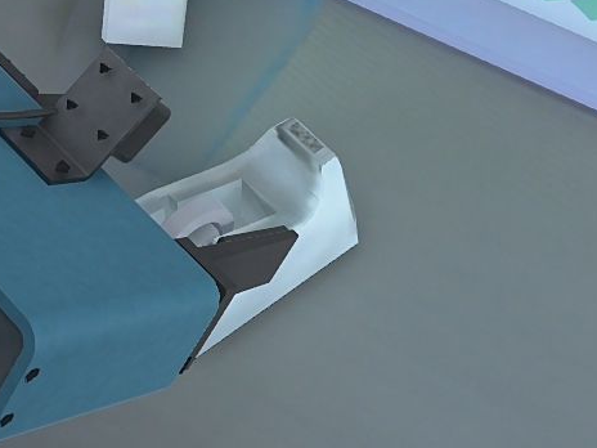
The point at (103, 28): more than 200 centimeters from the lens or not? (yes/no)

No.

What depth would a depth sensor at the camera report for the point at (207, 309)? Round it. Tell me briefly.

Looks like 45 centimeters.

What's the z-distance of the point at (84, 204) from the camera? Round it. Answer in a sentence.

The point at (84, 204) sits about 45 centimeters away.

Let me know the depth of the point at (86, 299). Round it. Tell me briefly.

41 centimeters.

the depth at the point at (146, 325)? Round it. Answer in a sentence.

I'd estimate 43 centimeters.

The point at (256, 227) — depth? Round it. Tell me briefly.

Somewhere near 60 centimeters.

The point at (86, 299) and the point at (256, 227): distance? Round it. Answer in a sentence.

My estimate is 19 centimeters.

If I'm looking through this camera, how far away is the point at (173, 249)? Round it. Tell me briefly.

Estimated at 46 centimeters.

